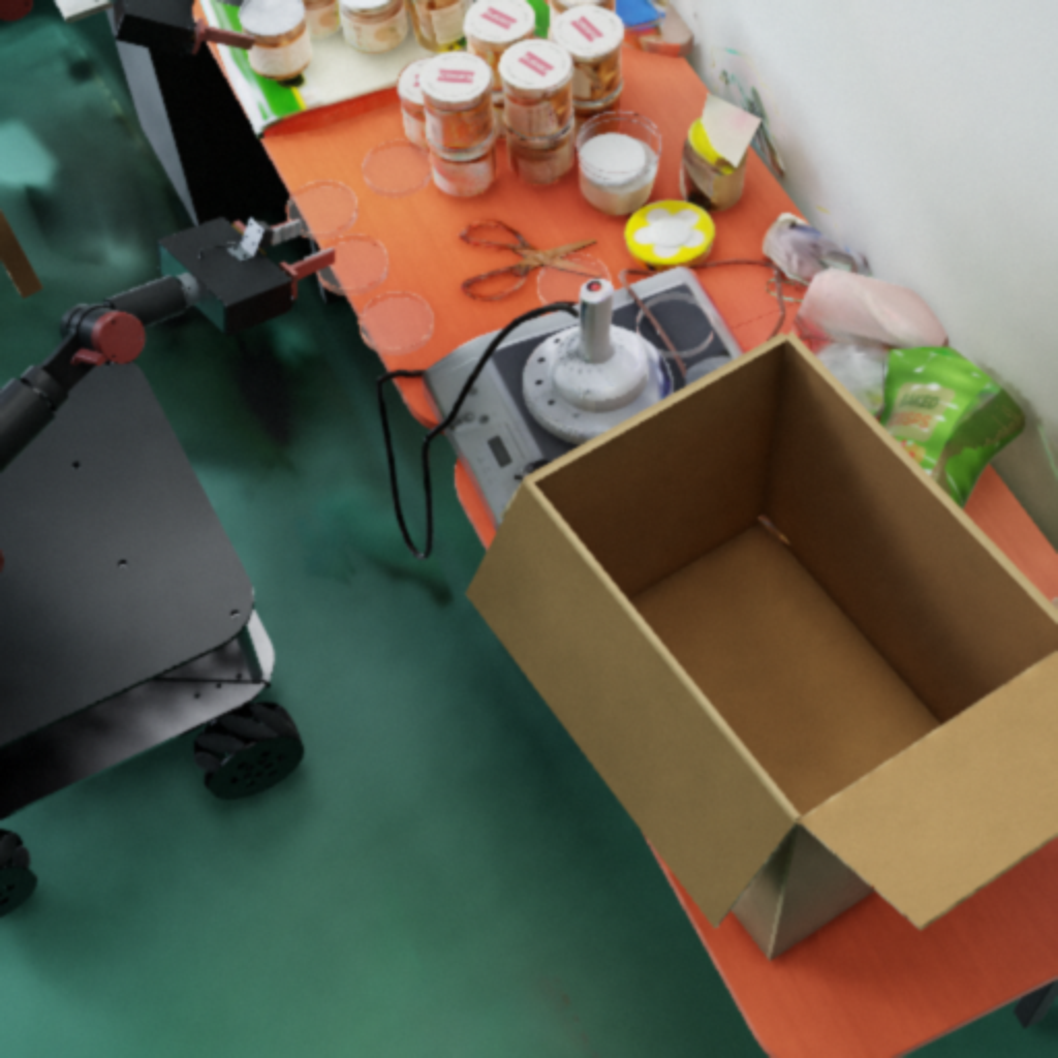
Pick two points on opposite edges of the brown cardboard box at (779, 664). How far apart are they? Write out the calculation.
Physical size ≈ 39.4 cm
Edges: (611, 790), (972, 521)
Size in the image = √((972 - 611)² + (790 - 521)²) = 450 px
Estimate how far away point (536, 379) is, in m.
1.984
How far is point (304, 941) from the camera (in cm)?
249.5
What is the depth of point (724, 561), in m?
1.935
